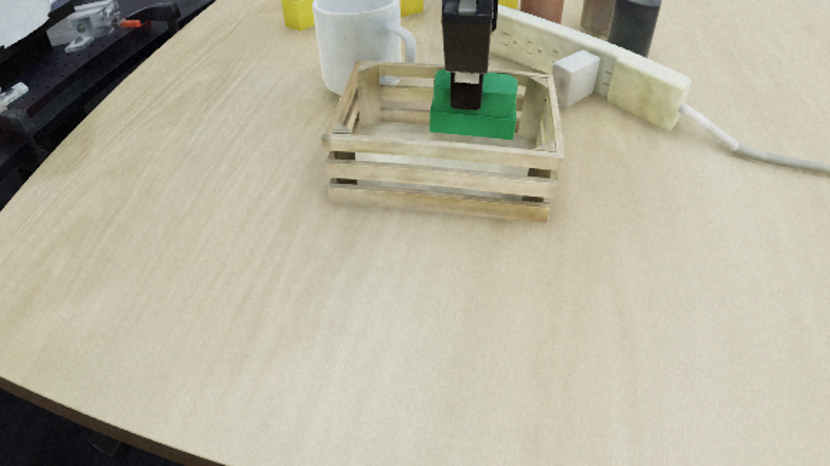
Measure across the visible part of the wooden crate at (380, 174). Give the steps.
Real size ≈ 15.8 cm
Edge pixels: (326, 128), (564, 149)
Size in pixels = √((564 − 326)² + (149 − 128)²) = 239 px
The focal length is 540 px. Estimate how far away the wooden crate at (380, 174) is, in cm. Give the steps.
Depth = focal length × real size ÷ size in pixels = 540 × 15.8 ÷ 239 = 35.7 cm
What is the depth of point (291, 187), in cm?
40.5
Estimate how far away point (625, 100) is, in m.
0.46
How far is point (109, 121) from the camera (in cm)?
48.6
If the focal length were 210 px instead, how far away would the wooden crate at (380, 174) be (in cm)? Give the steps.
Depth = focal length × real size ÷ size in pixels = 210 × 15.8 ÷ 239 = 13.9 cm
